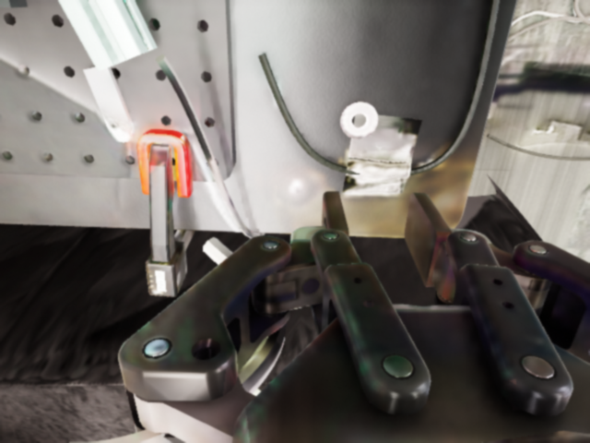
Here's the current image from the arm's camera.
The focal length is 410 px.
### In the photo, does the surface at (136, 294) appear to the left of the hand? True or false?
true

### The surface at (200, 257) sits on which side of the fingers, left or right?
left

### fingertips to the washer at (347, 126), forward component along the tool axis only (millimeters)? Leave out the unit.
92

### Need the vertical delta between the gripper's pointing axis and the washer at (347, 126) in end-effector coordinates. I need it in millimeters.
up: 14

### Straight-line distance, gripper fingertips to the surface at (44, 386) (millimeters)? Leave out the unit.
301

### Could you tell me how far to the left or right the washer at (347, 126) is from the fingers (millimeters)?
left: 3

### I'd like to know the vertical offset, gripper frame, from my fingers' line to the surface at (200, 257). I need it in millimeters.
down: 168

